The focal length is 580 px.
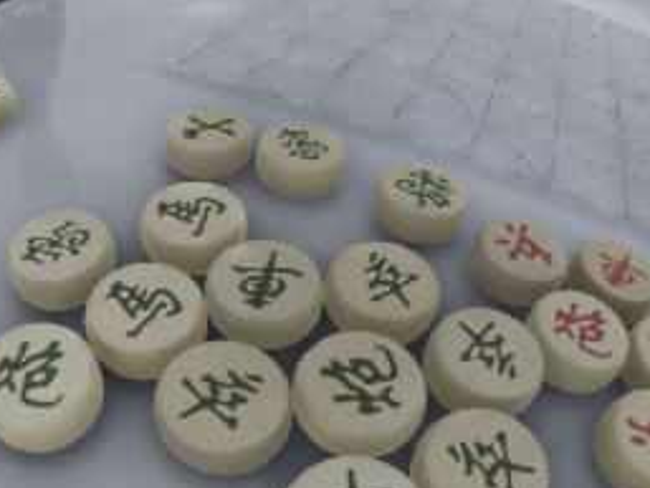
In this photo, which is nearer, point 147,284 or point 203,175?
point 147,284

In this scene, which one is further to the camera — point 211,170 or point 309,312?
point 211,170

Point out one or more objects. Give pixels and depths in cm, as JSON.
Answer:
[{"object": "translucent chess mat", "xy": [373, 74], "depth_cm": 30.8}]

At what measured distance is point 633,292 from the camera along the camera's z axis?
18.7cm

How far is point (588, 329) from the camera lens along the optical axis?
0.561 feet

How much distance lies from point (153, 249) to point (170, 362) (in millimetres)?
49

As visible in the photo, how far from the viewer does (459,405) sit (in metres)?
0.154

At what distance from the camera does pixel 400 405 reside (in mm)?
144

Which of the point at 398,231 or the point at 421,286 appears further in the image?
the point at 398,231

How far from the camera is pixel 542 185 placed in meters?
0.249

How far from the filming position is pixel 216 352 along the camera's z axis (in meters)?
0.150

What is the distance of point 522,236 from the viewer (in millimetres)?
202

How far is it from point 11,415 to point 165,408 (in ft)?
0.134

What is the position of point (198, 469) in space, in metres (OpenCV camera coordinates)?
(-0.032, 0.056, 0.134)

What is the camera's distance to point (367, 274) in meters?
0.178

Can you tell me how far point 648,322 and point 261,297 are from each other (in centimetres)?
13.1

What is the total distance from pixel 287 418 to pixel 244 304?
0.124 ft

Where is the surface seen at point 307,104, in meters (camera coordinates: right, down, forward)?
(-0.009, -0.067, 0.274)
